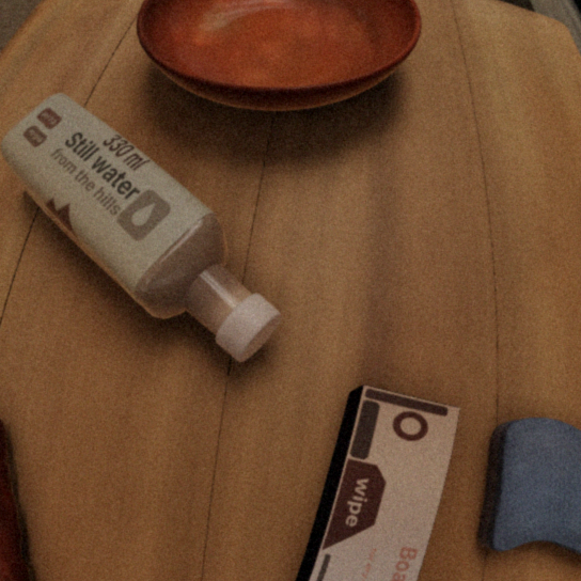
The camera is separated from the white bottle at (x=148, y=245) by 19 centimetres.
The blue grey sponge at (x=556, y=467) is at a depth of 19 centimetres.
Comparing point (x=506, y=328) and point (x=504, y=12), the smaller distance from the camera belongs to point (x=506, y=328).
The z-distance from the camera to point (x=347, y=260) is 25 centimetres.
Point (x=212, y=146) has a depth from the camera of 28 centimetres.
